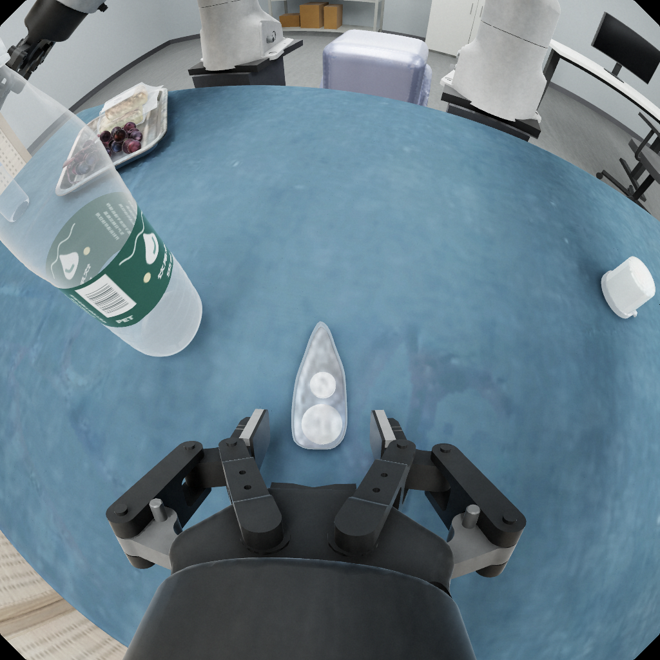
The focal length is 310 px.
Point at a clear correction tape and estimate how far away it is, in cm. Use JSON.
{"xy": [320, 427], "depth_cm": 18.1}
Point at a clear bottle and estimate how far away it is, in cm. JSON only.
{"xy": [48, 222], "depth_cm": 7.6}
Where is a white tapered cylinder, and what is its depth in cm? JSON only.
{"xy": [636, 288], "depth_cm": 19.4}
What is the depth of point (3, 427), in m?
0.179
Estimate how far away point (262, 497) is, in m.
0.083
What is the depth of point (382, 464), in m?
0.104
